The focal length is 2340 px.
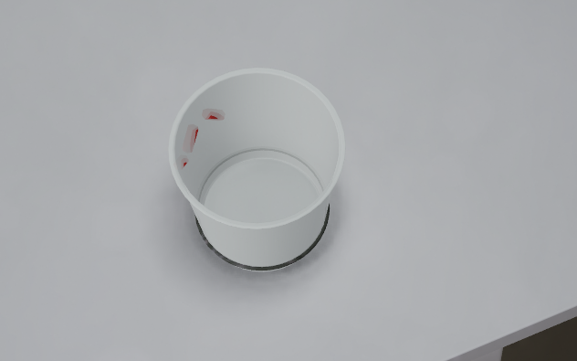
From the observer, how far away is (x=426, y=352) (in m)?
1.610

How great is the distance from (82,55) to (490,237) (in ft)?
1.074

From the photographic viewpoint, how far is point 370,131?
1.678m

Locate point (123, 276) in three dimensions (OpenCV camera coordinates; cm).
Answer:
(-11.6, 6.7, 163.8)

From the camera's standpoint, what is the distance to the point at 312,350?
1.612 meters

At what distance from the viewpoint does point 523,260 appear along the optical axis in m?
1.635

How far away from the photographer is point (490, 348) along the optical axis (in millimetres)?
1626

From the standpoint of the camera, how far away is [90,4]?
1.725 m

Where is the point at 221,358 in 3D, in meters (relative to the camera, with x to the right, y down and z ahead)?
(-0.046, 0.123, 1.611)

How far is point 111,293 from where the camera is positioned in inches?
64.27

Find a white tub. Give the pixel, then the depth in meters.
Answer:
[243, 195], 1.659 meters

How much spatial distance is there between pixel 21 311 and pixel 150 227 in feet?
0.356

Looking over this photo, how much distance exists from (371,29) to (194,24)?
130mm

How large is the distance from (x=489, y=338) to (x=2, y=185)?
14.32 inches

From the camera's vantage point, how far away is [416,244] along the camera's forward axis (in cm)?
164.2

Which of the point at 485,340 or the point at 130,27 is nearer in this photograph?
the point at 485,340
